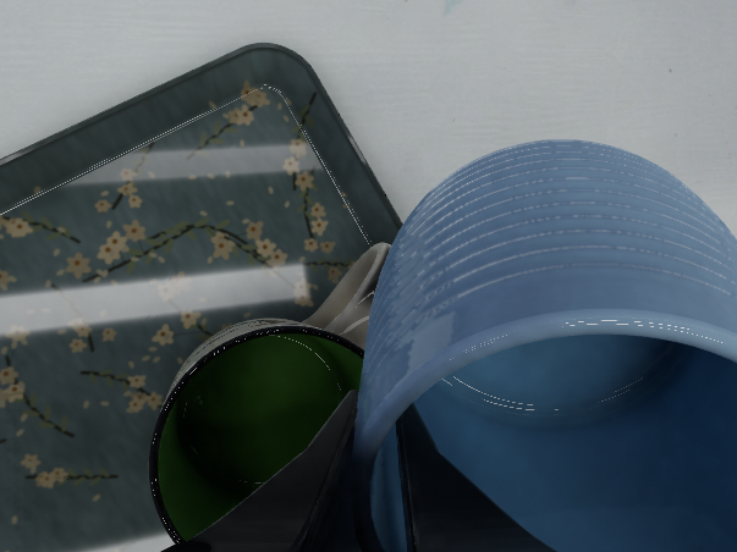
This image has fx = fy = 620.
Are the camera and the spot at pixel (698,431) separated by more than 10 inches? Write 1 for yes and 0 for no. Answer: 0
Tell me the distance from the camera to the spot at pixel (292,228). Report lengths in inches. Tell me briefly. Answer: Looks like 14.3 inches.
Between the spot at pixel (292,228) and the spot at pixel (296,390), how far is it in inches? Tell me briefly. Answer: approx 3.6 inches
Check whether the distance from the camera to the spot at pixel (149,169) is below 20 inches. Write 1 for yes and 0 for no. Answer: 1
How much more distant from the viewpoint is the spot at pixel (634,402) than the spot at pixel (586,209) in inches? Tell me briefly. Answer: Estimated 2.8 inches.
